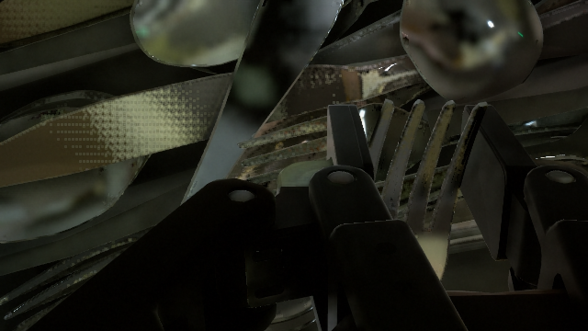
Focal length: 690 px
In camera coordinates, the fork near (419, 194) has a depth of 0.174 metres.
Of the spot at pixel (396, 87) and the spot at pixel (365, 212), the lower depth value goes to the spot at pixel (365, 212).
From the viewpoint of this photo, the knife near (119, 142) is 0.223 metres away.
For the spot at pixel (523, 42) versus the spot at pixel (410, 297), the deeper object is the spot at pixel (523, 42).
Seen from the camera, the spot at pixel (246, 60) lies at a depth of 0.215 metres.
